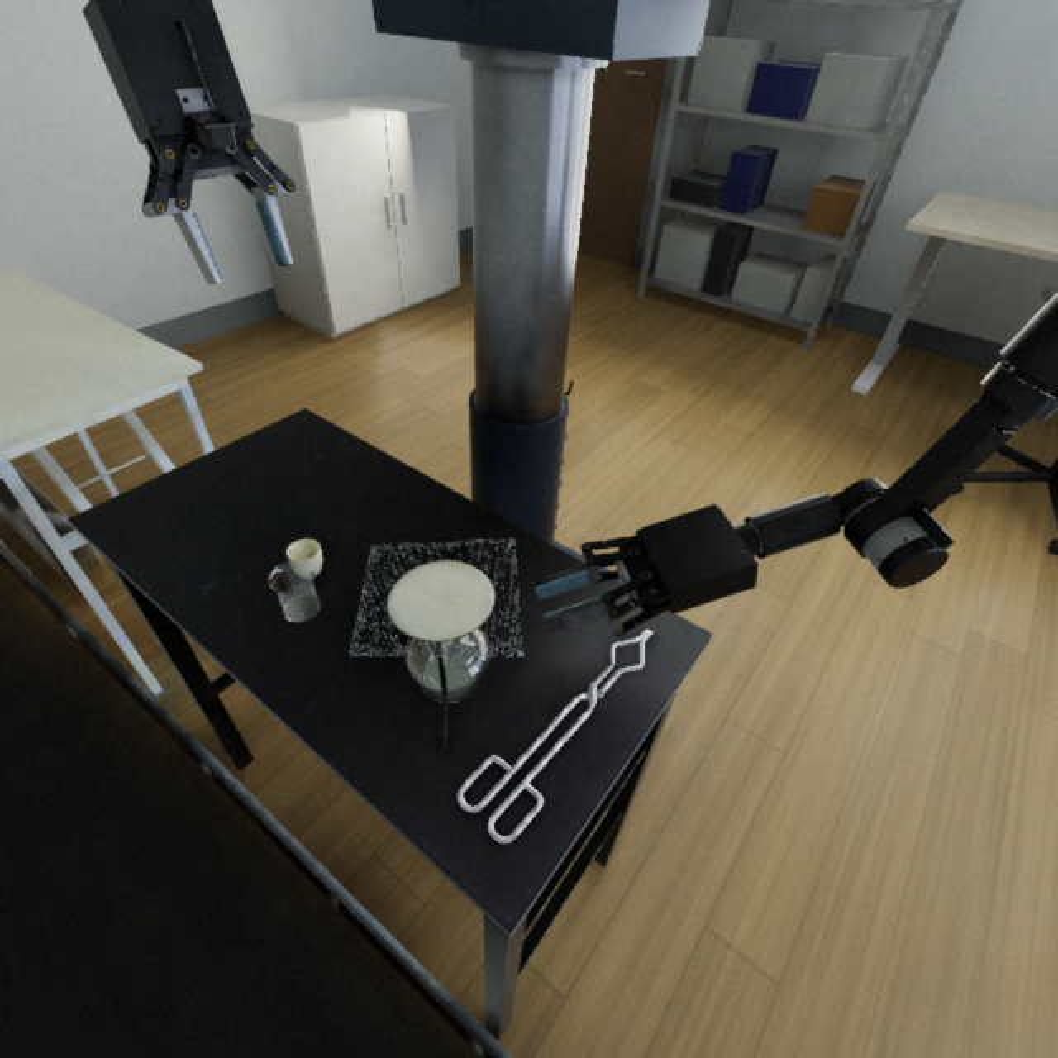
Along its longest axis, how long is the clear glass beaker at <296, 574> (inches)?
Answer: 2.9
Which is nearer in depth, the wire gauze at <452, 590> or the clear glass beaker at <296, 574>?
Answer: wire gauze
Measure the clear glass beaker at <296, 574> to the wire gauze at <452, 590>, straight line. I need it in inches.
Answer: 10.1
